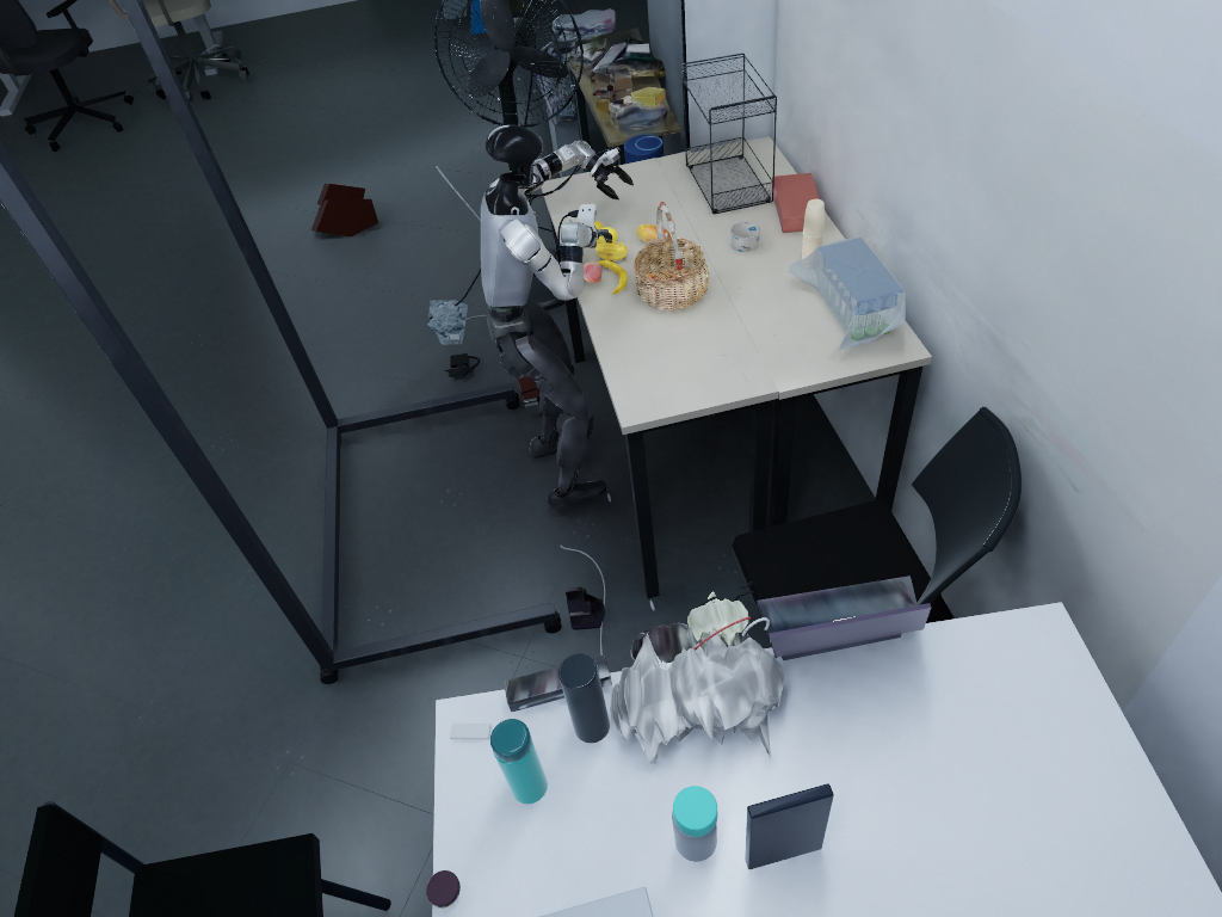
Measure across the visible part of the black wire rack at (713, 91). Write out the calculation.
Real size ~ 45.7 cm
Edges: (727, 56), (734, 210)
Size in the image = sqrt((734 - 727)**2 + (210 - 56)**2) = 154 px
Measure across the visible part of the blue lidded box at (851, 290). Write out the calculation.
Real size ~ 18.2 cm
Edges: (828, 305), (887, 268)
Size in the image = sqrt((887 - 828)**2 + (305 - 268)**2) = 70 px
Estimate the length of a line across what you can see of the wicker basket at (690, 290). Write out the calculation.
Real size ~ 19.8 cm
Edges: (636, 286), (692, 241)
Size in the image = sqrt((692 - 636)**2 + (286 - 241)**2) = 72 px
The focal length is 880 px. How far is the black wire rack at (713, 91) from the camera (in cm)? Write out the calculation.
Distance = focal length * real size / size in the image = 880 * 45.7 / 154 = 261.1 cm
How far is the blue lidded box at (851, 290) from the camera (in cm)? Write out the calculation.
Distance = focal length * real size / size in the image = 880 * 18.2 / 70 = 228.8 cm
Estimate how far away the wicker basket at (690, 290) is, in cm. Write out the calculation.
Distance = focal length * real size / size in the image = 880 * 19.8 / 72 = 242.0 cm
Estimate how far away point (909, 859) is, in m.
1.46
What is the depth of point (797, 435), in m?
3.13
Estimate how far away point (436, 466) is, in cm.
319.9
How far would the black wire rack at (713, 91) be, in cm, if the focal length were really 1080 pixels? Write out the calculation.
Distance = focal length * real size / size in the image = 1080 * 45.7 / 154 = 320.5 cm
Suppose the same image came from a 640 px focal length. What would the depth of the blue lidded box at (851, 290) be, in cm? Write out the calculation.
Distance = focal length * real size / size in the image = 640 * 18.2 / 70 = 166.4 cm
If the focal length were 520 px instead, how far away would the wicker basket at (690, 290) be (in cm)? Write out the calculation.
Distance = focal length * real size / size in the image = 520 * 19.8 / 72 = 143.0 cm
